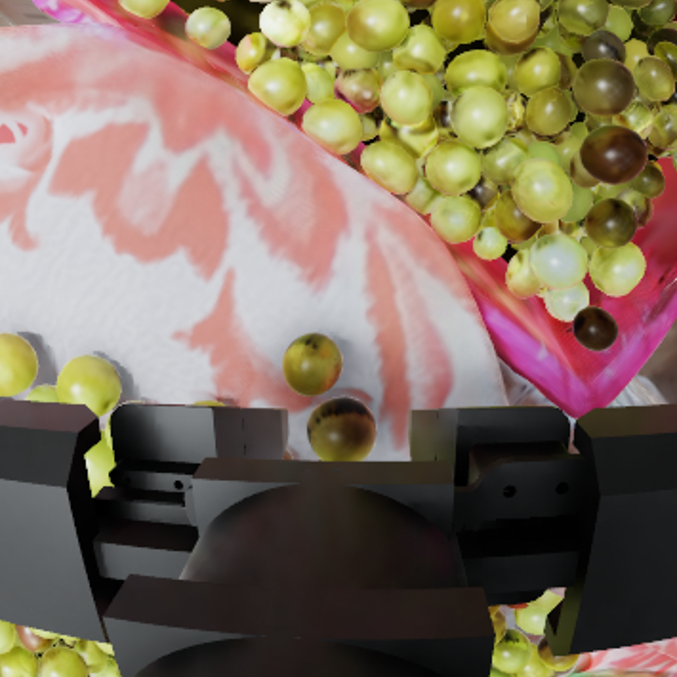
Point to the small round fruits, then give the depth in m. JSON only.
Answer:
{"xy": [538, 121], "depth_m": 0.284}

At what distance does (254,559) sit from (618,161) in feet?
0.854

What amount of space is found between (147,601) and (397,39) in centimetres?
29.4

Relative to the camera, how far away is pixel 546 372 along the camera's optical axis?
30.1 cm

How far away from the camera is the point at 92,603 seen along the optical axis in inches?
4.63

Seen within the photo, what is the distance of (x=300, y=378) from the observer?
0.241 m

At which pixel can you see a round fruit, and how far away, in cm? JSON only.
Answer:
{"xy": [336, 422], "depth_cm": 24.9}

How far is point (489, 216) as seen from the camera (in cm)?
33.7

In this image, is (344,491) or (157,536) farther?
(157,536)

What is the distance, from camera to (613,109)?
262mm

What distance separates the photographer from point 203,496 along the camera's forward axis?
0.104 m

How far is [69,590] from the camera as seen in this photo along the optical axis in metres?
0.117

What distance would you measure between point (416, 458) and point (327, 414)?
0.243 ft

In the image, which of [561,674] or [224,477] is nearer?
[224,477]

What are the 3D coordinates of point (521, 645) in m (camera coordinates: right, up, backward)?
(0.116, -0.201, -0.329)

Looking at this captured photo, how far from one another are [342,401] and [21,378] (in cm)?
15.9

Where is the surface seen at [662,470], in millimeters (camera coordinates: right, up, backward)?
(67, -28, -105)

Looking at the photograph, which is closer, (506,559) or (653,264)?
(506,559)

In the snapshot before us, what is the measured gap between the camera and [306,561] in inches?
3.06
